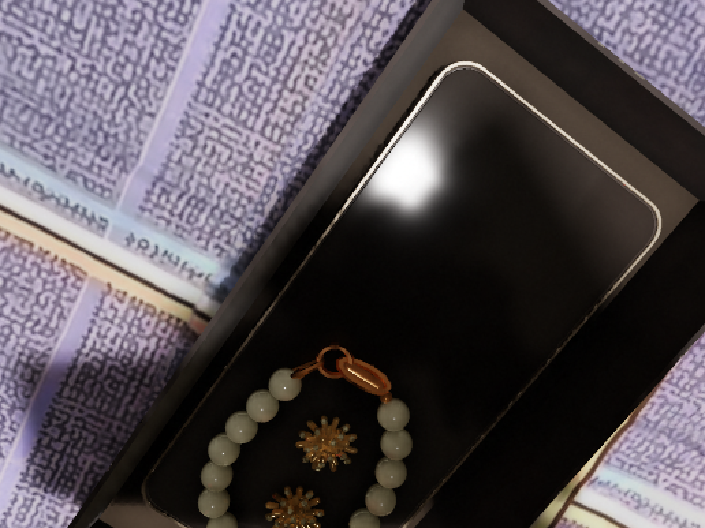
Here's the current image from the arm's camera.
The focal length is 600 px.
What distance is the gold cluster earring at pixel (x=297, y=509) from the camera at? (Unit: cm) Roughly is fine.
18 cm
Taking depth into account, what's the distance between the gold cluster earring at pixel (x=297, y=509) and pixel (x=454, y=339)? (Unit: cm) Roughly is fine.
7 cm
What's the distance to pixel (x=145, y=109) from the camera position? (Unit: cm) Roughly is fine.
17 cm
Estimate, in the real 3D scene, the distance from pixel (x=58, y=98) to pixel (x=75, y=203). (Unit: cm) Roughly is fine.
3 cm
